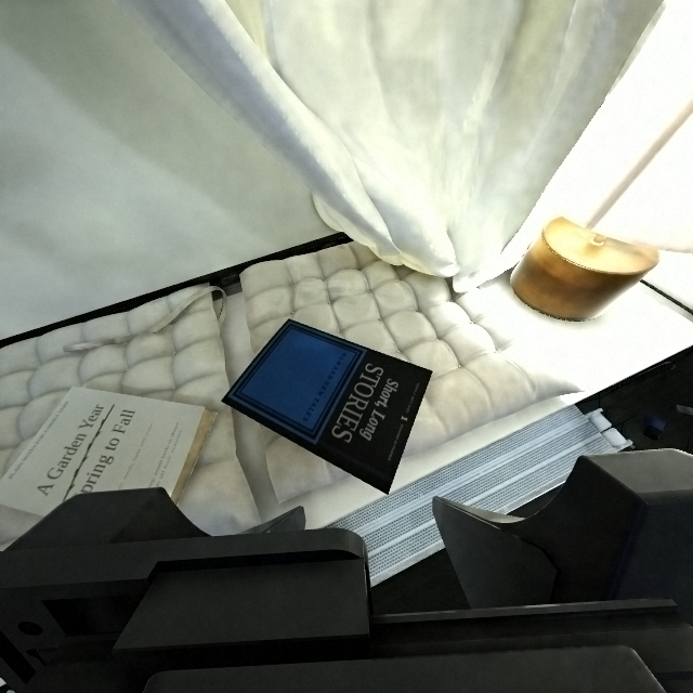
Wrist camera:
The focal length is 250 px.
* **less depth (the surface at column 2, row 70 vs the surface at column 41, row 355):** The surface at column 2, row 70.
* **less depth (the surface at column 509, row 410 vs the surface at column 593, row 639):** The surface at column 593, row 639.
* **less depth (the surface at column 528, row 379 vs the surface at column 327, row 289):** The surface at column 528, row 379.
